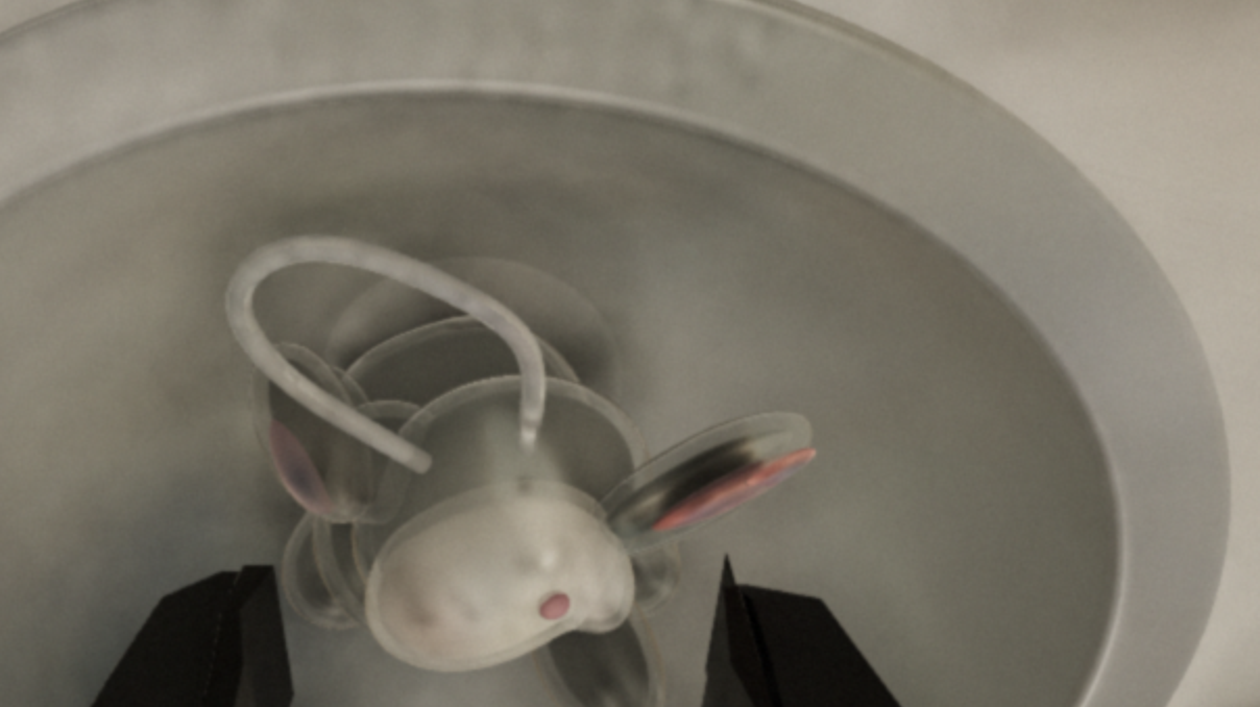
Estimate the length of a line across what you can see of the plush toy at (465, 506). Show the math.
Physical size ≈ 4.0 cm
Edge pixels: (403, 660), (536, 333)
Size in pixels = √((536 - 403)² + (660 - 333)²) = 353 px
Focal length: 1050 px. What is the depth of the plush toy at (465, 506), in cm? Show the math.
Distance = focal length × physical size / size in pixels = 1050 × 4.0 / 353 = 11.9 cm
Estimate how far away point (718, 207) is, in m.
0.131
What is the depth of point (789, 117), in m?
0.078
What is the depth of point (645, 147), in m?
0.123
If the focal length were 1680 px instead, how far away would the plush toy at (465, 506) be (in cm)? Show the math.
Distance = focal length × physical size / size in pixels = 1680 × 4.0 / 353 = 19.0 cm
